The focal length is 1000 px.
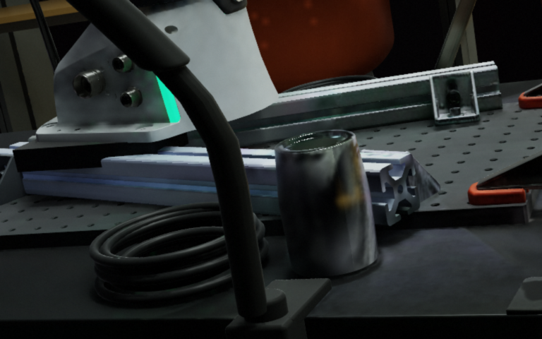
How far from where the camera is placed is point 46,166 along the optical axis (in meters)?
0.874

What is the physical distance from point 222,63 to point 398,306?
0.331m

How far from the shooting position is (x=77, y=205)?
870mm

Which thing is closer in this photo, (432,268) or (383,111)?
(432,268)

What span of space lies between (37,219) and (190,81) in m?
0.378

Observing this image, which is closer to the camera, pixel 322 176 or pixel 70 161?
pixel 322 176

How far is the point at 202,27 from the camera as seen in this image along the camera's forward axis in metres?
0.828

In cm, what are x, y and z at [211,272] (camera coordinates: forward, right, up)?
(65.5, -3.9, -6.7)

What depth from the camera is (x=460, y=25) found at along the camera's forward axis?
1.145 m

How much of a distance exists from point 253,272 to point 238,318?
0.041 meters

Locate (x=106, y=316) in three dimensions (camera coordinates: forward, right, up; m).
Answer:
(0.641, -0.105, -0.093)

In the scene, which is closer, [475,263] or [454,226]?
[475,263]

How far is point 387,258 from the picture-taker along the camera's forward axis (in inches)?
25.66

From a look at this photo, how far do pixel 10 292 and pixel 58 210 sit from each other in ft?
0.517

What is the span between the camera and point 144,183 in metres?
0.838

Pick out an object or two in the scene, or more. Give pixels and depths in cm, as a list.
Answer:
- steel cup (322, 234): 62.6 cm

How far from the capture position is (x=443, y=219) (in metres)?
0.685

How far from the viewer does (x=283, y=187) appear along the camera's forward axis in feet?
2.078
